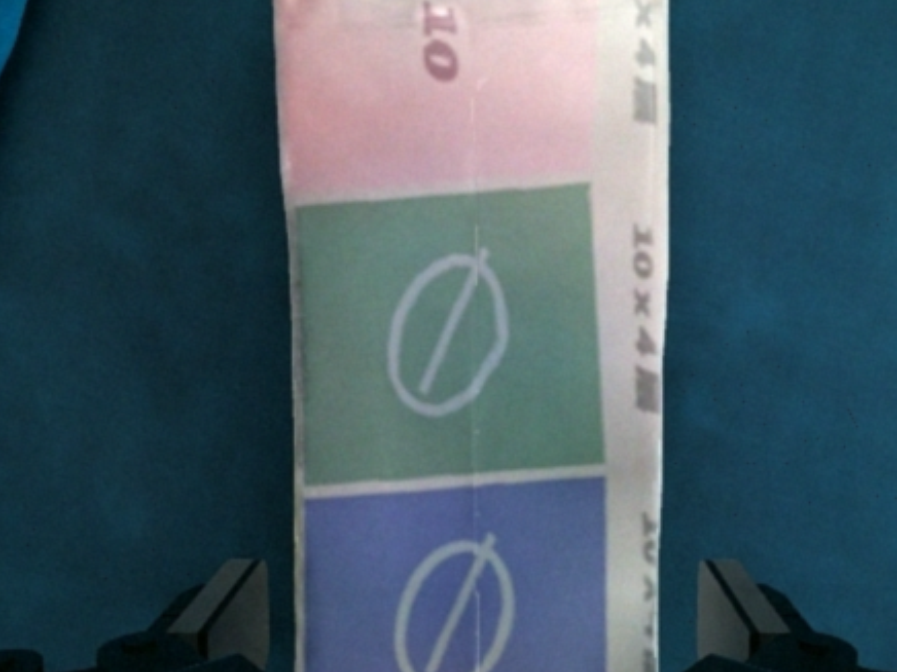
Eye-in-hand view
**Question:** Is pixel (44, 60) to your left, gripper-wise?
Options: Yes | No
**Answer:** Yes

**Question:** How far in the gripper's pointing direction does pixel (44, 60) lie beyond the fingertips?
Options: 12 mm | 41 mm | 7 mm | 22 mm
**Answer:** 41 mm

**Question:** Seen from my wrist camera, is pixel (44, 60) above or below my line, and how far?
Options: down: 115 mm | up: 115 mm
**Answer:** up: 115 mm

